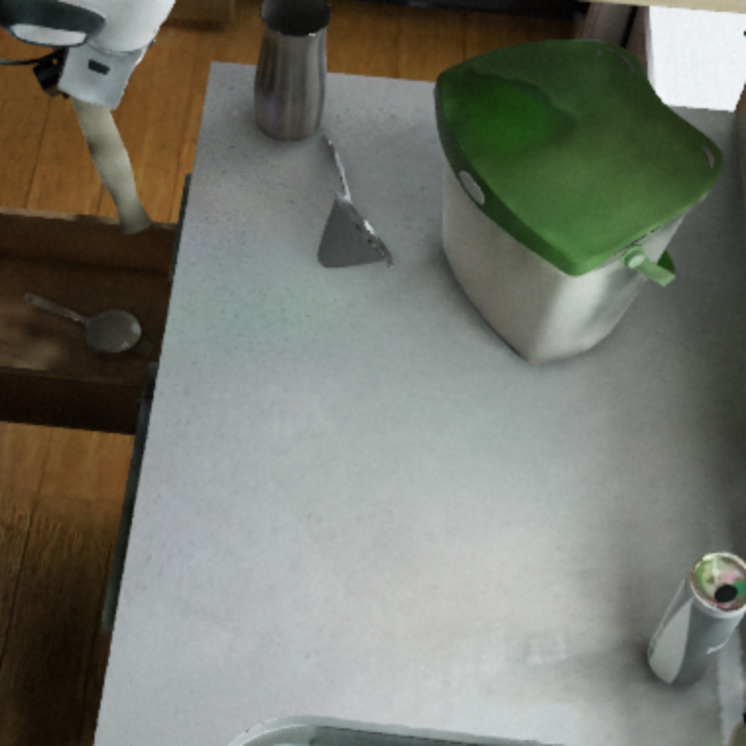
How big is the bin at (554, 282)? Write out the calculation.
Actual size ≈ 28.8 cm
Edge pixels: (457, 63), (643, 284)
Size in pixels = √((643 - 457)² + (284 - 63)²) = 289 px
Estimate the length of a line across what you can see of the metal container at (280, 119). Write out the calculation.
Actual size ≈ 7.7 cm
Edge pixels: (258, 62), (326, 67)
Size in pixels = √((326 - 258)² + (67 - 62)²) = 68 px
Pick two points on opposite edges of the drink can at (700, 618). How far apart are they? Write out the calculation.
Actual size ≈ 5.5 cm
Edge pixels: (673, 602), (730, 636)
Size in pixels = √((730 - 673)² + (636 - 602)²) = 66 px
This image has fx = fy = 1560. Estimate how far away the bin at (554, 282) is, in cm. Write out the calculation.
Distance from the camera = focal length · actual size / size in pixels = 1560 · 28.8 / 289 = 155.5 cm
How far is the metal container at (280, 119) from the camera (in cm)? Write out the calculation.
Distance from the camera = focal length · actual size / size in pixels = 1560 · 7.7 / 68 = 176.6 cm
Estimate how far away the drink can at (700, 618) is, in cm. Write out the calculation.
Distance from the camera = focal length · actual size / size in pixels = 1560 · 5.5 / 66 = 130.0 cm
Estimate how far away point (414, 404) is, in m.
1.596
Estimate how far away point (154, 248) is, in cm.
205.7
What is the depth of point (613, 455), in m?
1.564
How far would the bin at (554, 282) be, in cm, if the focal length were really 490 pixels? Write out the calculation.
Distance from the camera = focal length · actual size / size in pixels = 490 · 28.8 / 289 = 48.8 cm
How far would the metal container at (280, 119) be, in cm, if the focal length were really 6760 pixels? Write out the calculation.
Distance from the camera = focal length · actual size / size in pixels = 6760 · 7.7 / 68 = 765.5 cm
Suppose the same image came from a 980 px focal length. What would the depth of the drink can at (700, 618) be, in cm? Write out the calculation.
Distance from the camera = focal length · actual size / size in pixels = 980 · 5.5 / 66 = 81.7 cm
